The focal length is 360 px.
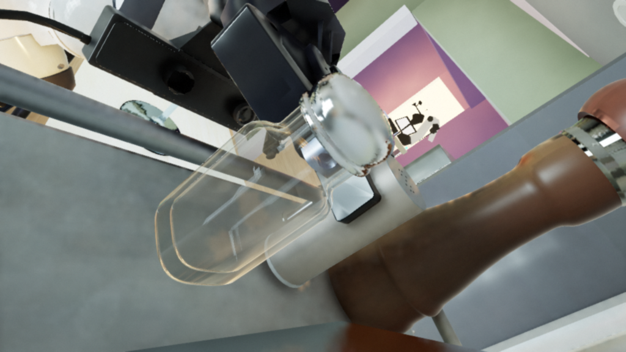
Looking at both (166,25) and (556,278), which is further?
(556,278)

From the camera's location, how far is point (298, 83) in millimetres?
155

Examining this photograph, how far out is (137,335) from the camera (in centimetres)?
11.8

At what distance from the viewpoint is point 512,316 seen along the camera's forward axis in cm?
82.0

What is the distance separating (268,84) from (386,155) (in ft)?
0.230

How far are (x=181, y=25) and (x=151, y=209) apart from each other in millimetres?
215

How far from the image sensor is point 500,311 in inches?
32.91

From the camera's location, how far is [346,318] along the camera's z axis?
0.726 ft

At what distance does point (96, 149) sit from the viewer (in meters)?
0.149

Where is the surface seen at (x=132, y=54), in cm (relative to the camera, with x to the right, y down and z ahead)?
(-11.6, -7.8, 23.1)

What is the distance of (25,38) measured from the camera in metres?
0.518

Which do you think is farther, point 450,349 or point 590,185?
point 590,185

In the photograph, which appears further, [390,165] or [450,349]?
[390,165]

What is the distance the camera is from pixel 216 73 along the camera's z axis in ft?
0.901

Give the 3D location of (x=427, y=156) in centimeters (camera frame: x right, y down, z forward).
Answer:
(33.9, -5.7, 106.7)

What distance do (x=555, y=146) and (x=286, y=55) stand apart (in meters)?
0.150

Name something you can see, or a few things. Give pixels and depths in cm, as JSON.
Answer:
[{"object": "clear glass container", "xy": [228, 228], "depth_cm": 12.3}]

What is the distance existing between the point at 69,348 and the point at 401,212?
0.127m
